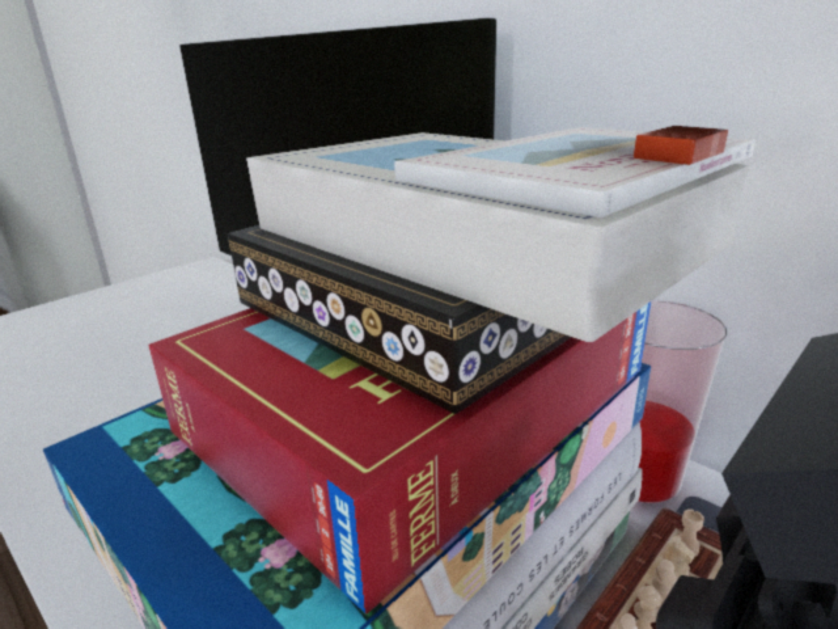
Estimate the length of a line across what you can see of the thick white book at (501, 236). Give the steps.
Actual span ≈ 25.8 cm
Endpoints: (257, 212), (713, 257)
Span in pixels = sqrt((713 - 257)^2 + (257 - 212)^2) = 458 px
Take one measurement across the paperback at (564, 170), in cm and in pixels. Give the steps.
Actual span ≈ 13.1 cm
Endpoints: (406, 159), (693, 179)
Span in pixels = sqrt((693 - 406)^2 + (179 - 159)^2) = 288 px
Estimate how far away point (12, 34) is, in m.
1.500
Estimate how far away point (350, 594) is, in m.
0.239
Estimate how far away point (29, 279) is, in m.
1.678
